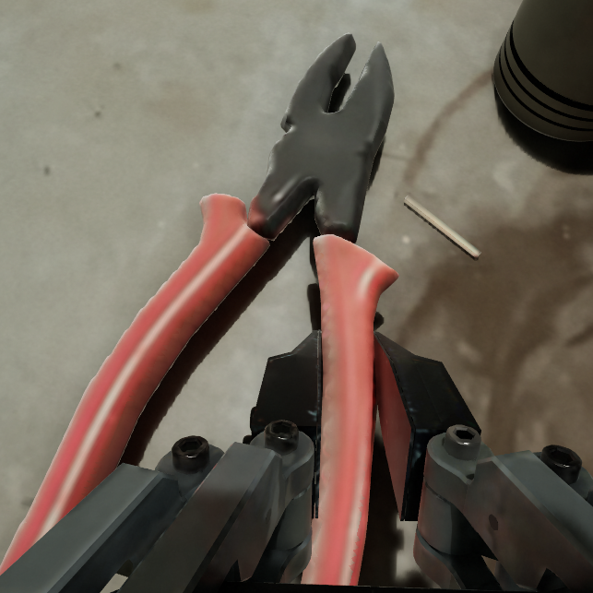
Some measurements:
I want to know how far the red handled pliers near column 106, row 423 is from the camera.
I'd say 117 millimeters.
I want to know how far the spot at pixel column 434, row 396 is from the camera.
I'd say 82 millimeters.
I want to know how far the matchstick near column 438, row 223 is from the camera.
I'd say 158 millimeters.
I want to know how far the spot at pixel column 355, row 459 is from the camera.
I'd say 103 millimeters.
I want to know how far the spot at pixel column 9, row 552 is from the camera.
I'd say 108 millimeters.
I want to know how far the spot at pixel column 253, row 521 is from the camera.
I'd say 49 millimeters.
